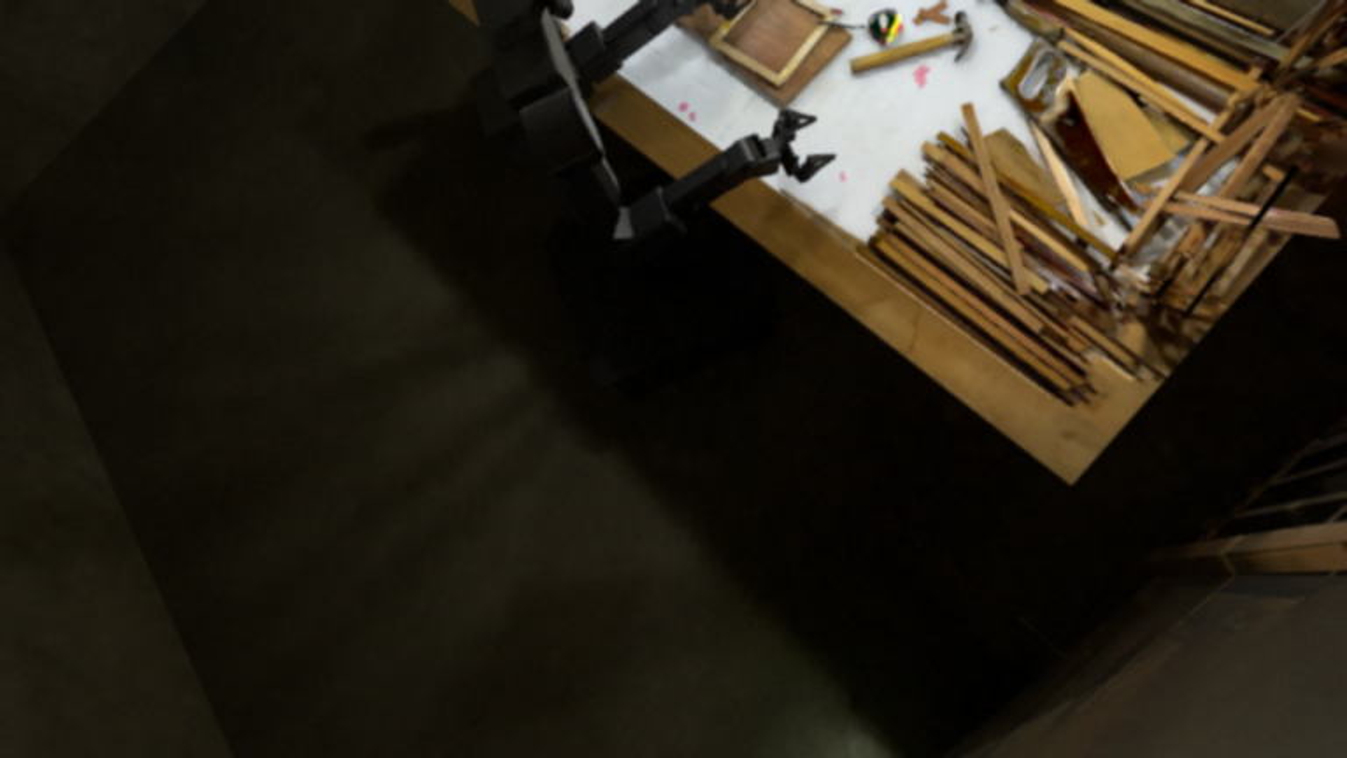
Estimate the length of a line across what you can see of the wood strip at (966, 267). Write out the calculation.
True size ~ 41.3 cm
Endpoints: (884, 198), (1040, 329)
Apparent size = sqrt((1040 - 884)**2 + (329 - 198)**2) = 204 px
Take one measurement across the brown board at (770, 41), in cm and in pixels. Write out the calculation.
True size ~ 16.1 cm
Endpoints: (755, 61), (798, 7)
Apparent size = sqrt((798 - 755)**2 + (61 - 7)**2) = 69 px
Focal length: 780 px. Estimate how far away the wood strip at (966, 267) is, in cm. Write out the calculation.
Distance from the camera = focal length * true size / apparent size = 780 * 41.3 / 204 = 157.9 cm
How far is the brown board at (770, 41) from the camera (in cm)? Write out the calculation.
Distance from the camera = focal length * true size / apparent size = 780 * 16.1 / 69 = 182.0 cm
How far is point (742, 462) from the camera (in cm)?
241.2
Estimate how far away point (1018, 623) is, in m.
2.08
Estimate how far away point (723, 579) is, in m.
2.35
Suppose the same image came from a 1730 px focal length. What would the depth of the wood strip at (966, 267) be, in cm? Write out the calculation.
Distance from the camera = focal length * true size / apparent size = 1730 * 41.3 / 204 = 350.2 cm
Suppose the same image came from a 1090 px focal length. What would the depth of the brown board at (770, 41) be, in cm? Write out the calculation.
Distance from the camera = focal length * true size / apparent size = 1090 * 16.1 / 69 = 254.3 cm
